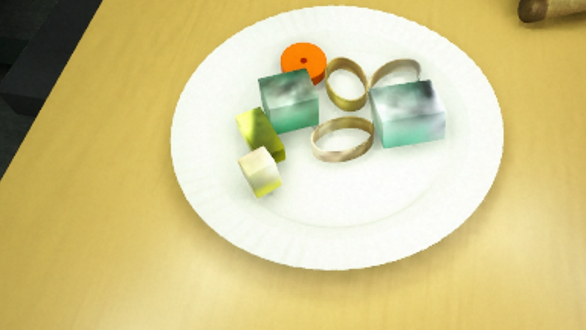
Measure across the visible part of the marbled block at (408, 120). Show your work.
True size ≈ 4.0 cm
Edge pixels: (403, 84), (412, 143)
Size in the image = √((412 − 403)² + (143 − 84)²) = 60 px
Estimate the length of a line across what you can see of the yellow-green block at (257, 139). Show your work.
True size ≈ 2.1 cm
Edge pixels: (247, 145), (274, 130)
Size in the image = √((274 − 247)² + (145 − 130)²) = 31 px
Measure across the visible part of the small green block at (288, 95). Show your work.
True size ≈ 3.8 cm
Edge pixels: (283, 73), (297, 129)
Size in the image = √((297 − 283)² + (129 − 73)²) = 58 px
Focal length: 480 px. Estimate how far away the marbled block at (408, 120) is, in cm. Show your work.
Depth = focal length × true size ÷ size in the image = 480 × 4.0 ÷ 60 = 32.0 cm
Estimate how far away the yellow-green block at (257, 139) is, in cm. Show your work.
Depth = focal length × true size ÷ size in the image = 480 × 2.1 ÷ 31 = 32.5 cm
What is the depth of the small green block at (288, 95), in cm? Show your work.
Depth = focal length × true size ÷ size in the image = 480 × 3.8 ÷ 58 = 31.4 cm
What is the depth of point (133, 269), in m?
0.30
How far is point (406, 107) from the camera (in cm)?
32.1
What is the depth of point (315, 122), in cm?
34.4
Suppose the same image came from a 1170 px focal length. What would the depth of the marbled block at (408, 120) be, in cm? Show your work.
Depth = focal length × true size ÷ size in the image = 1170 × 4.0 ÷ 60 = 78.0 cm
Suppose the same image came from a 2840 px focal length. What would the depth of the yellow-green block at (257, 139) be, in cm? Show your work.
Depth = focal length × true size ÷ size in the image = 2840 × 2.1 ÷ 31 = 192.4 cm
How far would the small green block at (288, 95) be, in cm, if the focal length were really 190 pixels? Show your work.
Depth = focal length × true size ÷ size in the image = 190 × 3.8 ÷ 58 = 12.4 cm
